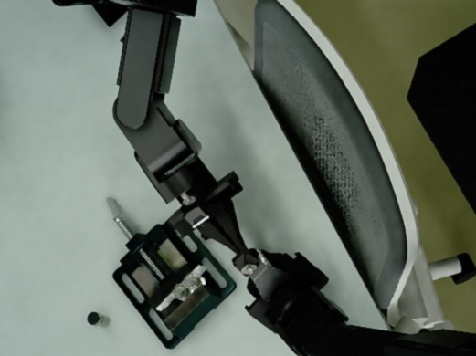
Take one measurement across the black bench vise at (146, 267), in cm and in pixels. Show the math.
Real size ~ 11.7 cm
Edge pixels: (121, 289), (181, 238)
Size in the image = sqrt((181 - 121)**2 + (289 - 238)**2) = 79 px
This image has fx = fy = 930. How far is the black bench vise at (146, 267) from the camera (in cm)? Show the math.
Depth = focal length * real size / size in the image = 930 * 11.7 / 79 = 137.7 cm
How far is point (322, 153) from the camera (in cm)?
129.7
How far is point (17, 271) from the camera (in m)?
1.44
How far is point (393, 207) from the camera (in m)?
1.08
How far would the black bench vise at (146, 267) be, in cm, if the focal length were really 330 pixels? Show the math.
Depth = focal length * real size / size in the image = 330 * 11.7 / 79 = 48.9 cm
